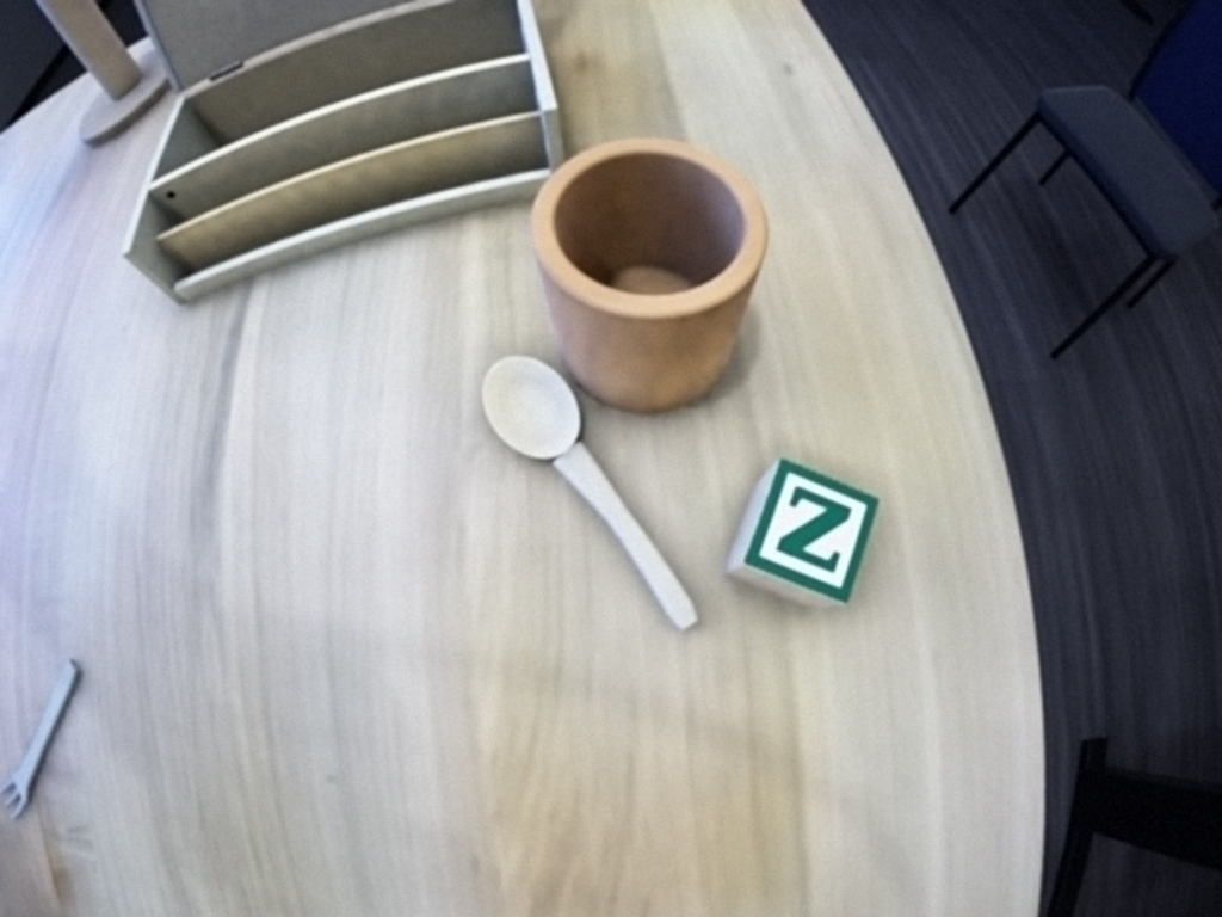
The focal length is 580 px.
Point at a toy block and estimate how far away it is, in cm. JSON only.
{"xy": [828, 531], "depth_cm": 13.3}
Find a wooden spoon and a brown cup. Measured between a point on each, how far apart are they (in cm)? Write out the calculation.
Wooden spoon: at (534, 411), depth ≈ 17.1 cm
Brown cup: at (641, 268), depth ≈ 18.2 cm
Gap in the image plane ≈ 5.8 cm
Depth gap = 18.2 − 17.1 = 1.1 cm
Distance = √(gap in the image plane² + depth gap²) = √(5.8² + 1.1²) = 5.9 cm
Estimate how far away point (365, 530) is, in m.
0.165
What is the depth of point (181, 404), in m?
0.180
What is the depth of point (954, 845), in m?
0.131
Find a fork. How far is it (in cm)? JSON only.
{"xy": [32, 762], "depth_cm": 13.3}
